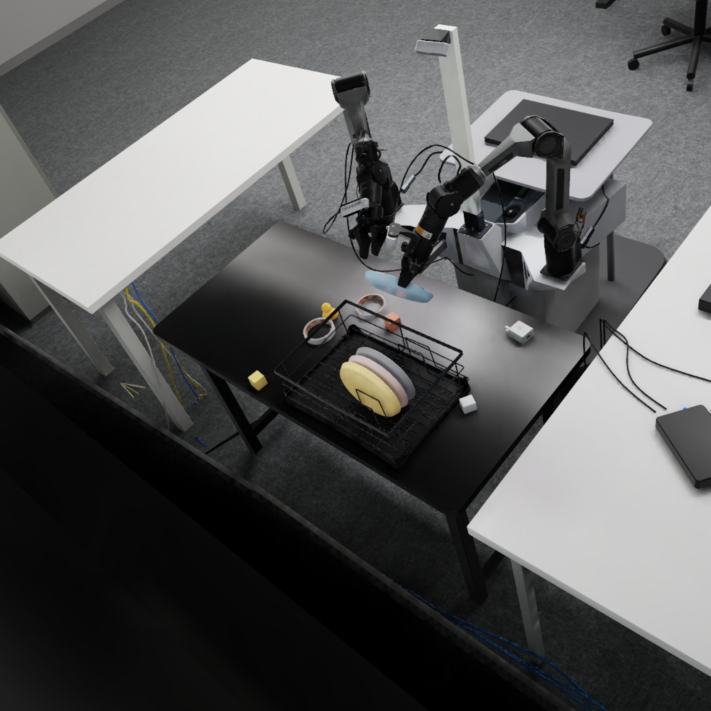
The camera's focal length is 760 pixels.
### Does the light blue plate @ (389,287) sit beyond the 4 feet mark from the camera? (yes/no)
yes

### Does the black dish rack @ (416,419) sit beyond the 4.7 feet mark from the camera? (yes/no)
yes

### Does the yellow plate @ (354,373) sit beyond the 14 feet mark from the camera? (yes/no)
no

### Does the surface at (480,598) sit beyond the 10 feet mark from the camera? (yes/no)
no

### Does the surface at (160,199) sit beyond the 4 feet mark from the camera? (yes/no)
yes

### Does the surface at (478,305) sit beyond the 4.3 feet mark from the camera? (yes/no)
yes

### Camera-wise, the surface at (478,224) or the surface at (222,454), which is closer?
surface at (478,224)

